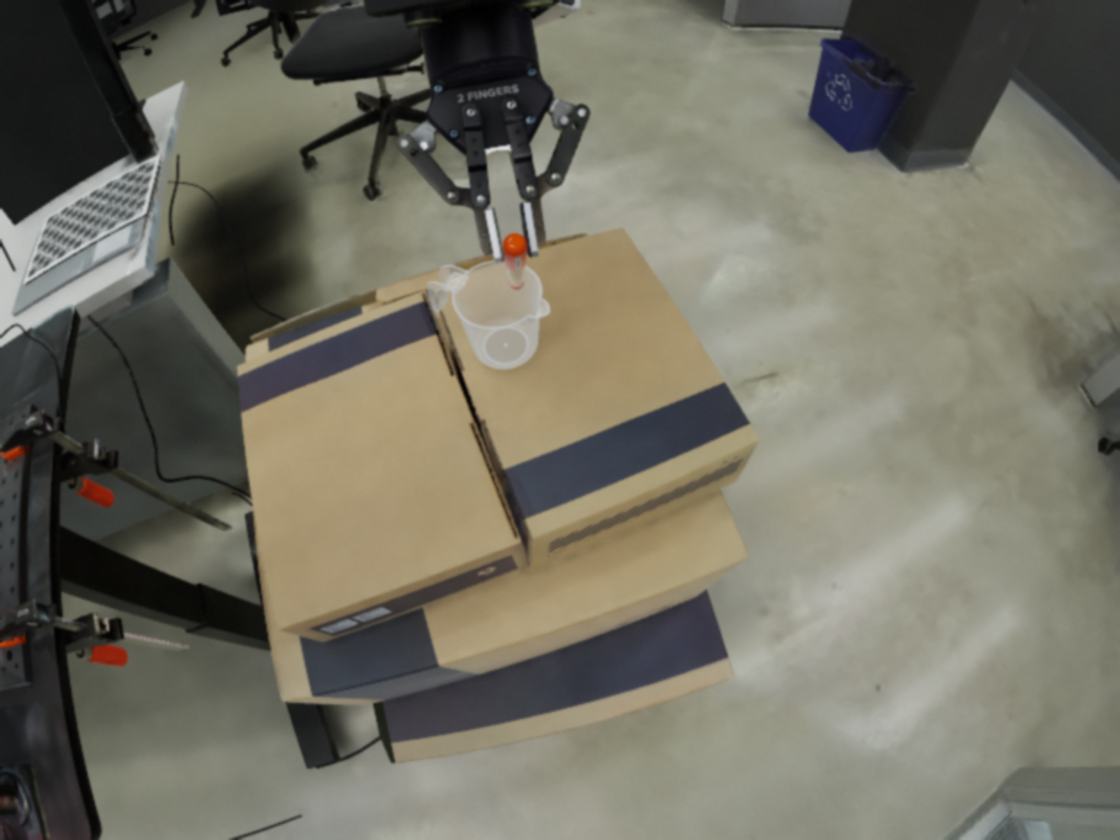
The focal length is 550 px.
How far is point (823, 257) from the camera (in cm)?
160.7
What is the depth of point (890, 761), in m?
0.935
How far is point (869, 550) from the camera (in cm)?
117.3
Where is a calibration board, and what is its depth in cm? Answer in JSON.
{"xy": [64, 239], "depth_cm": 66.5}
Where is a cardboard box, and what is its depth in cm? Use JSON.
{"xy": [371, 417], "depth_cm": 53.8}
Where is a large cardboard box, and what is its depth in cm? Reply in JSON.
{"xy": [610, 589], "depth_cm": 56.1}
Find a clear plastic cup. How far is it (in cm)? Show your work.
Position in the image: (509, 320)
Opposite edges: (464, 270), (536, 348)
Size in the image = sqrt((536 - 464)^2 + (348 - 270)^2) = 106 px
True size ≈ 10.5 cm
Distance = focal length * true size / size in the image = 550 * 10.5 / 106 = 54.5 cm
